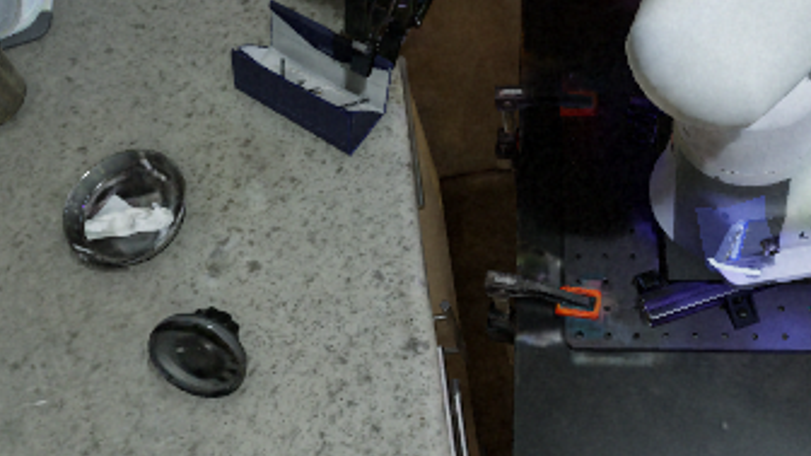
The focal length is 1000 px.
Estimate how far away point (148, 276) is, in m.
1.018
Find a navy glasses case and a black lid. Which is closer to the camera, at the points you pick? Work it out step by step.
Navy glasses case: pixel (295, 30), depth ≈ 109.3 cm
Black lid: pixel (189, 355), depth ≈ 91.7 cm
Depths: 91.7 < 109.3
Answer: black lid
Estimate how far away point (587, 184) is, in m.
0.986
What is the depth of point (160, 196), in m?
1.058
